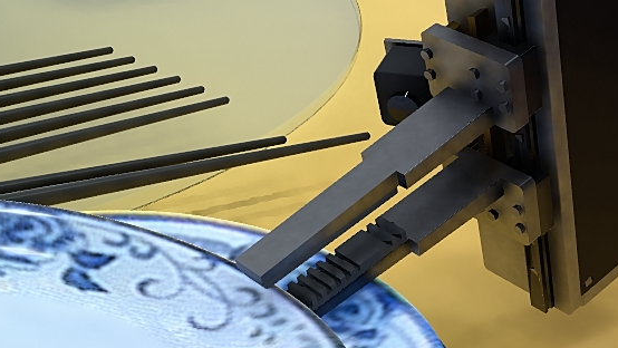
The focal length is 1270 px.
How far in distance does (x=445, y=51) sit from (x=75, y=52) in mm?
286

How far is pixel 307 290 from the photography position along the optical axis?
389 millimetres

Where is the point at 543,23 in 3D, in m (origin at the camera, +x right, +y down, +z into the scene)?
(0.070, -0.045, 0.383)

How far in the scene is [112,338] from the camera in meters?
0.352

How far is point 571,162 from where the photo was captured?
421mm

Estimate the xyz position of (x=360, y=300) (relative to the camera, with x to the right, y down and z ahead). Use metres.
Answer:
(0.016, 0.040, 0.397)

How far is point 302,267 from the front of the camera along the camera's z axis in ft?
1.354

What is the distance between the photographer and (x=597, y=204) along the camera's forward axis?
0.441 meters

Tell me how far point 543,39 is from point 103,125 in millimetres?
231

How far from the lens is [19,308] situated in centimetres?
35.6

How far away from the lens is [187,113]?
23.13 inches

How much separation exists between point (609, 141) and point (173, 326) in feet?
0.538

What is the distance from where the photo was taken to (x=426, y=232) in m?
0.404

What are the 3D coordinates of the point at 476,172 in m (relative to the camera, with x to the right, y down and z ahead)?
(0.056, -0.001, 0.423)

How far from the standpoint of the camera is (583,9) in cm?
39.3

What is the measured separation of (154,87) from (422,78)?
0.701 feet

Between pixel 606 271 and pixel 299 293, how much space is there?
133 mm
